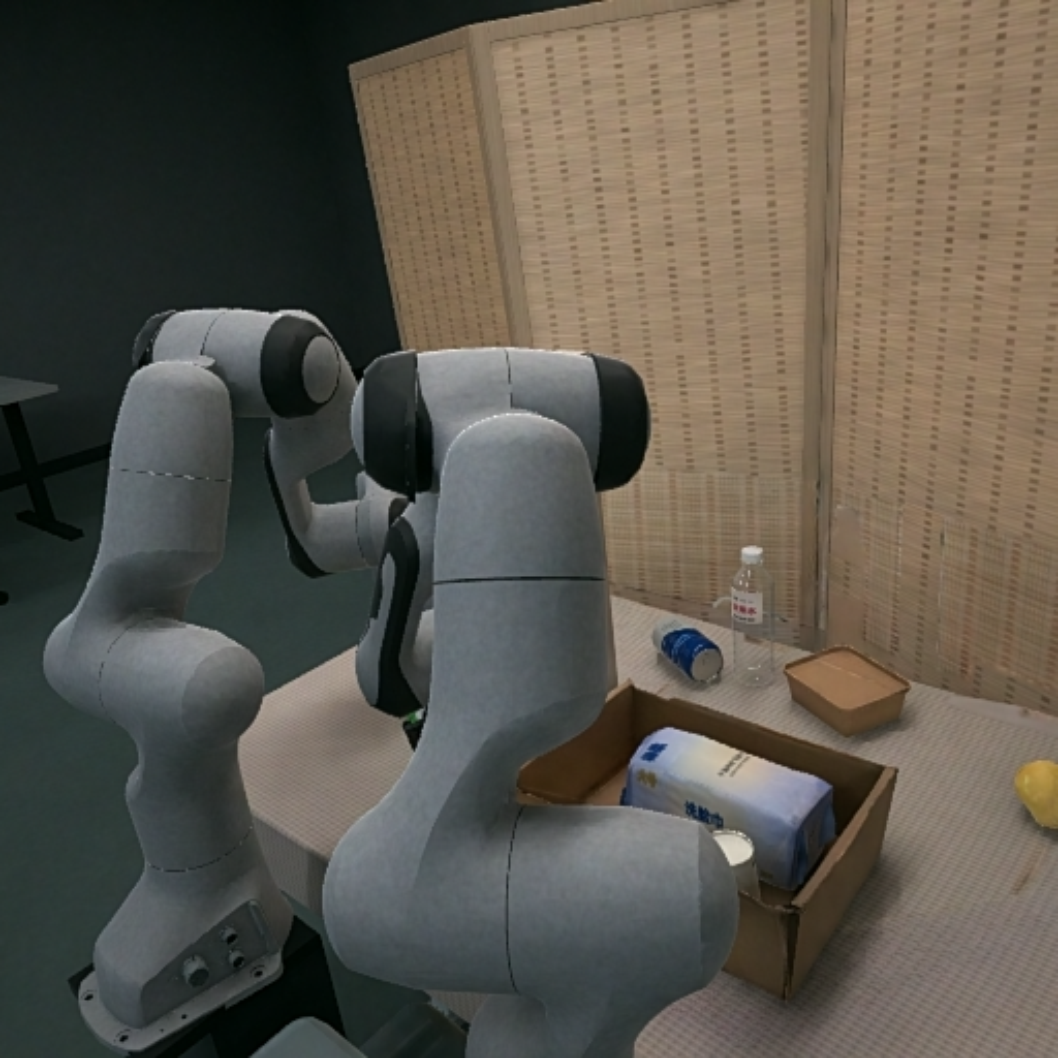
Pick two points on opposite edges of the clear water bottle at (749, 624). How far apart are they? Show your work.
True size ≈ 6.1 cm
Opposite edges: (731, 624), (774, 624)
Apparent size = 774 - 731 = 43 px
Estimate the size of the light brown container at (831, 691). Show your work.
True size ≈ 15.2 cm
Opposite edges: (795, 660), (893, 718)
Apparent size = sqrt((893 - 795)^2 + (718 - 660)^2) = 114 px
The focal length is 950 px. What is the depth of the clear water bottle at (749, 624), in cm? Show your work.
Depth = focal length * true size / apparent size = 950 * 6.1 / 43 = 134.8 cm
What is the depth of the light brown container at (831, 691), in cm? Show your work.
Depth = focal length * true size / apparent size = 950 * 15.2 / 114 = 126.7 cm
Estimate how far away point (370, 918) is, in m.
0.554
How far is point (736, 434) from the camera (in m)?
1.725
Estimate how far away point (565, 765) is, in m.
1.158
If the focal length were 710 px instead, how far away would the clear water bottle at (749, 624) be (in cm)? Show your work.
Depth = focal length * true size / apparent size = 710 * 6.1 / 43 = 100.7 cm
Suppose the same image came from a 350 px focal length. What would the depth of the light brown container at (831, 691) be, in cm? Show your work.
Depth = focal length * true size / apparent size = 350 * 15.2 / 114 = 46.7 cm
